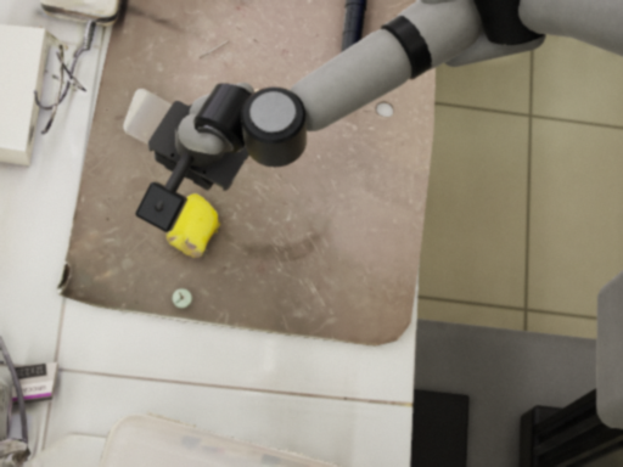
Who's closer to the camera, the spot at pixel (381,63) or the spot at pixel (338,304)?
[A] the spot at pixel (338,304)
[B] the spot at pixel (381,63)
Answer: [B]
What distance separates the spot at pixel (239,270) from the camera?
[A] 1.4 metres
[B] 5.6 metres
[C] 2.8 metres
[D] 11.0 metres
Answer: [A]
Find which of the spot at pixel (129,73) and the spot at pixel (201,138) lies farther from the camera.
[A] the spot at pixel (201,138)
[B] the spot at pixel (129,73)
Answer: [B]
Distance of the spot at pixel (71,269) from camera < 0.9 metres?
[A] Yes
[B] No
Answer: [B]
